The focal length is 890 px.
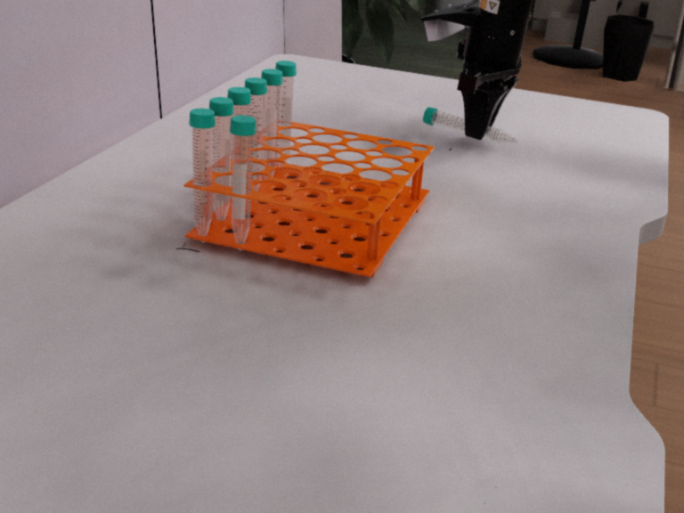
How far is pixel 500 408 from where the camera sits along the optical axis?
0.590 m

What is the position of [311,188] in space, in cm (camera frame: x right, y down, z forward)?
(-2.6, -5.9, 76.2)

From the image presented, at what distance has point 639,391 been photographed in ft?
6.400

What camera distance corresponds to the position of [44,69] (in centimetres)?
87.1

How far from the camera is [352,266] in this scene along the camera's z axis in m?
0.739

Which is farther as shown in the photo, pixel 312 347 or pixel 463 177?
pixel 463 177

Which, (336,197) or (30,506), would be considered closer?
(30,506)

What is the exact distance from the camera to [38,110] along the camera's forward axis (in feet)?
2.868

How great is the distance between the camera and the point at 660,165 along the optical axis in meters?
1.045

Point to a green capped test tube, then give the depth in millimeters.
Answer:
[245, 152], 725 millimeters

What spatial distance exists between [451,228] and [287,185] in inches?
6.90

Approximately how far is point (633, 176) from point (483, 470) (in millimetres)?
576

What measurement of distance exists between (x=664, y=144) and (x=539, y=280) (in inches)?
18.09

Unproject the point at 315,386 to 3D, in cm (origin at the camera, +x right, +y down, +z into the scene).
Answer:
(-1.8, 8.8, 59.9)

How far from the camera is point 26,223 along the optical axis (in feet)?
2.606

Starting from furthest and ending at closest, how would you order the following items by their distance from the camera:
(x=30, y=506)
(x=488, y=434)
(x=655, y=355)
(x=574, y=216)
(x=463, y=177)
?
(x=655, y=355)
(x=463, y=177)
(x=574, y=216)
(x=488, y=434)
(x=30, y=506)

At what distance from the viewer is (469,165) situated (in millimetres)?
1001

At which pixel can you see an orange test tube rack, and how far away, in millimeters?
[367,250], 751 millimeters

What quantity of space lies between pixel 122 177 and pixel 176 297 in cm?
25.5
